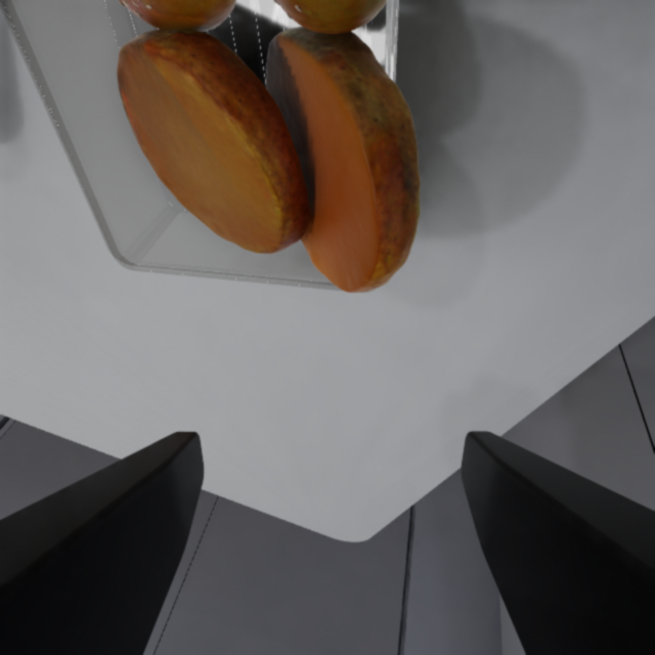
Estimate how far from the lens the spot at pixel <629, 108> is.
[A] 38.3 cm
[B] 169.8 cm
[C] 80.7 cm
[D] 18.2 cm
[D]
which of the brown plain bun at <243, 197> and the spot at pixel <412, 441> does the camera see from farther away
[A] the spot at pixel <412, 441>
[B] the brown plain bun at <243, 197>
[A]
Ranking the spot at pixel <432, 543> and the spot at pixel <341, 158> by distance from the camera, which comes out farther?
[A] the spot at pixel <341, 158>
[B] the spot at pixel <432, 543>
[B]
